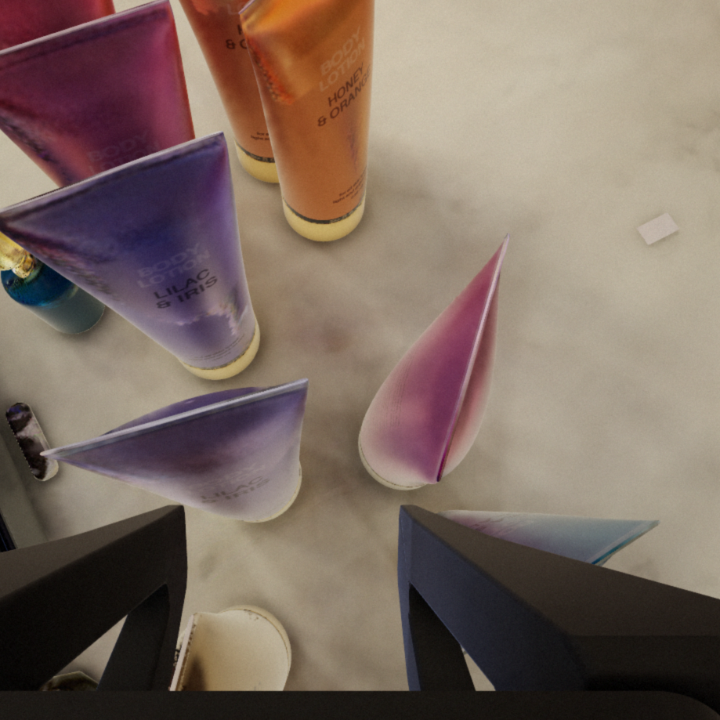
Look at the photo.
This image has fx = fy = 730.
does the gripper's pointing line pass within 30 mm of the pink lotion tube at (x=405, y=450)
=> no
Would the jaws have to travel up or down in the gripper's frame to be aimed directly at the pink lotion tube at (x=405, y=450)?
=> down
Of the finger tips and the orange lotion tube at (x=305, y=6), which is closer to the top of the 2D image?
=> the orange lotion tube at (x=305, y=6)
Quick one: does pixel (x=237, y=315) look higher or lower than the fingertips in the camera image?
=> higher
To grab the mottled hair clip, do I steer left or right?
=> left
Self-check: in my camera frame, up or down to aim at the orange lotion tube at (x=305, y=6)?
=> up
